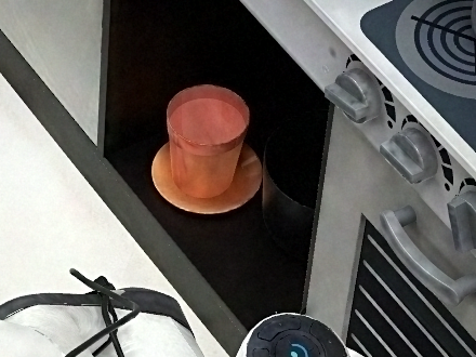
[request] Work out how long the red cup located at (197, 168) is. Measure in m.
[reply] 0.10
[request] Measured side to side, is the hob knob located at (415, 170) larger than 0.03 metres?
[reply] yes
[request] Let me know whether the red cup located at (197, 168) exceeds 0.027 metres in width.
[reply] yes
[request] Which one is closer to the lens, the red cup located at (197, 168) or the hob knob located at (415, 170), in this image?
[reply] hob knob
